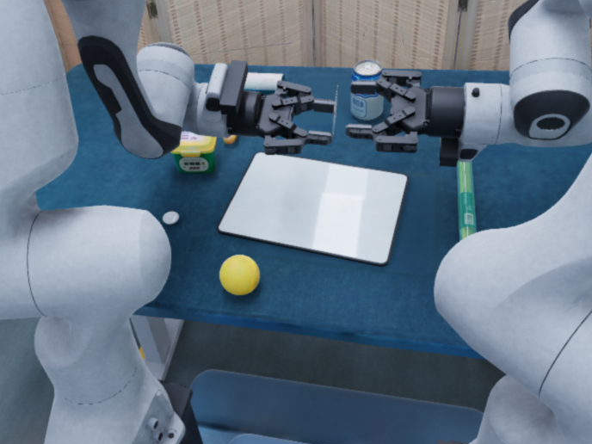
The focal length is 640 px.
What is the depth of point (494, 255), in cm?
53.4
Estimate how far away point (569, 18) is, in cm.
81.7
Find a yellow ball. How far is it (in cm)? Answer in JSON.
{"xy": [240, 278], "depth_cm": 98.9}
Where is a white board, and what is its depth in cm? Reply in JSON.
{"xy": [347, 196], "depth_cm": 115.6}
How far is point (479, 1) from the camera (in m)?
1.419
